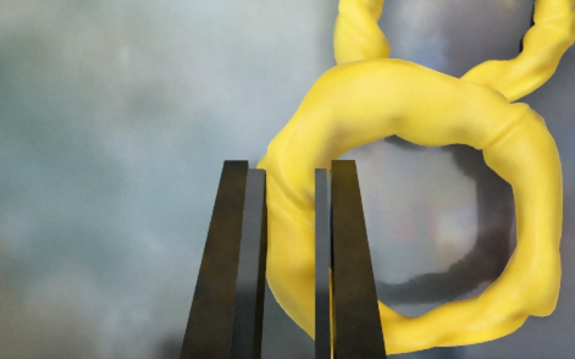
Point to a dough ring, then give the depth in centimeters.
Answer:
(405, 111), 13.1 centimeters

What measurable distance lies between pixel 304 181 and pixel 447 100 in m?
0.028

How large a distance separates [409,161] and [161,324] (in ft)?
0.233

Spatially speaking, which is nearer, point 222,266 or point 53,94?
point 222,266

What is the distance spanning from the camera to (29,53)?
0.590 ft

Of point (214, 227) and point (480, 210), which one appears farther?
point (480, 210)

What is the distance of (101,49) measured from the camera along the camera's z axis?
0.588ft

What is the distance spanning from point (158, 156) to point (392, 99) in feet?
0.232

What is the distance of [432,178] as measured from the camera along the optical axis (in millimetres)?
180

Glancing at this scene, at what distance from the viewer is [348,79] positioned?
0.428 feet

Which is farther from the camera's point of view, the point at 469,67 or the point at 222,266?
the point at 469,67

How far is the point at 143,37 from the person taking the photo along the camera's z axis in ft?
0.586

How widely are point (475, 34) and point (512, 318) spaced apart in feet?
0.238

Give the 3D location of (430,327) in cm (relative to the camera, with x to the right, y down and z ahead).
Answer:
(2.5, 2.6, 13.3)

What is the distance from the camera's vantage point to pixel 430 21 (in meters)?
0.176

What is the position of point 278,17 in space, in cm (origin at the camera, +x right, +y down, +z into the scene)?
(-0.2, -3.7, 17.7)

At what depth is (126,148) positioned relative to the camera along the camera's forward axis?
182mm

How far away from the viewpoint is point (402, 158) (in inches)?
7.08
